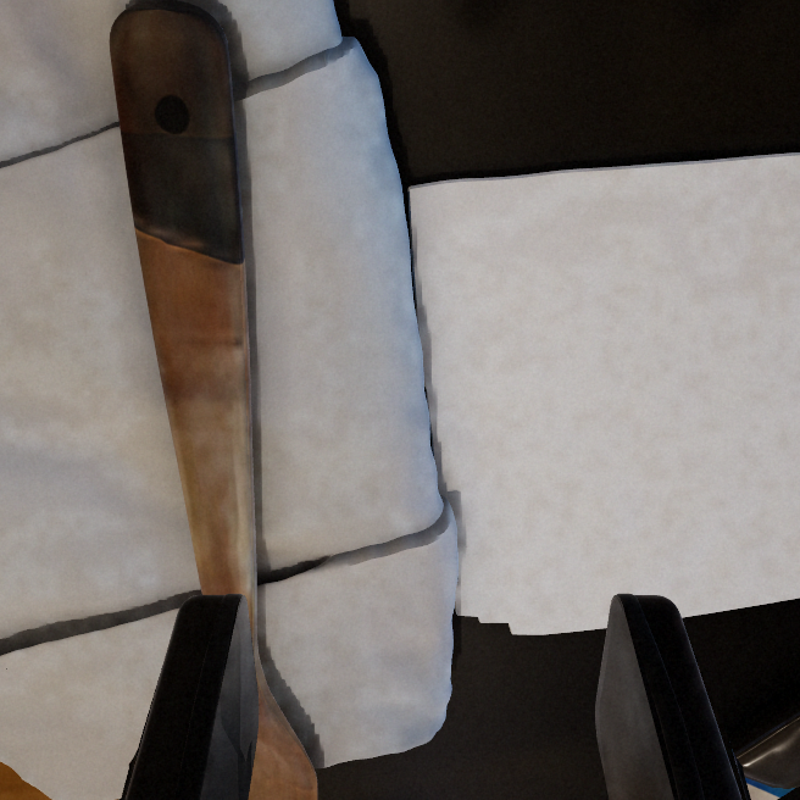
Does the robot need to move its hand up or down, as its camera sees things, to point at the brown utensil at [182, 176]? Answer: up
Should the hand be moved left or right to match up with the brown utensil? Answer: left
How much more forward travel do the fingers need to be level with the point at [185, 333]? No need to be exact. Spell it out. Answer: five inches
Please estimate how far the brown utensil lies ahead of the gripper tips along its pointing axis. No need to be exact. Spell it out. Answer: four inches
